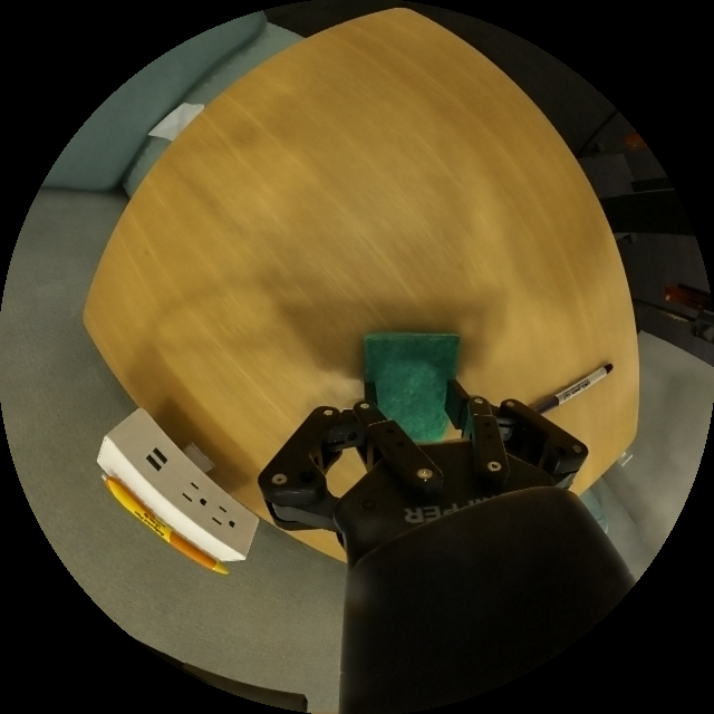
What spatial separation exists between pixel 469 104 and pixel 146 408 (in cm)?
39.3

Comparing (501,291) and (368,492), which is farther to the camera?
(501,291)

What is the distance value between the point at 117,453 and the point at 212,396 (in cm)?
9.4

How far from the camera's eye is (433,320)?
6.14 inches

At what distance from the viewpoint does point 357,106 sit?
0.106m

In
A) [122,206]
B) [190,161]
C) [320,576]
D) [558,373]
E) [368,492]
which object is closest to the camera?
[368,492]

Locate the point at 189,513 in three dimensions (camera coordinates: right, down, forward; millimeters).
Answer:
(-119, 111, 122)

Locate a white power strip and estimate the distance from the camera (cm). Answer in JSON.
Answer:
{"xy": [171, 470], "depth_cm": 13.2}

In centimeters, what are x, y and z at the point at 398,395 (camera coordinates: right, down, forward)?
(2.7, 2.5, 15.9)

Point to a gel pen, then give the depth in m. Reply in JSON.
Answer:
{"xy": [575, 391], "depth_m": 0.162}

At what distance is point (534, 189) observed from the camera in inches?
4.71

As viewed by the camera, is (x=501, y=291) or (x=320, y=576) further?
(x=320, y=576)

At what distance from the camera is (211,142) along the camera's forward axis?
0.111 m

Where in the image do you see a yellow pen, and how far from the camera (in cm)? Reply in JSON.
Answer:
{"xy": [134, 502], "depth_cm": 11.4}

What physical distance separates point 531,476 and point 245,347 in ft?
0.590

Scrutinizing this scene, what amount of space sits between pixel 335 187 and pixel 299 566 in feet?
1.577

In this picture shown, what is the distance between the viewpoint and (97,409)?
0.190 metres

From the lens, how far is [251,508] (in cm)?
22.6

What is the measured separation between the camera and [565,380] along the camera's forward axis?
17.0 centimetres

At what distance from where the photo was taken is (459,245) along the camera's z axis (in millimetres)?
139
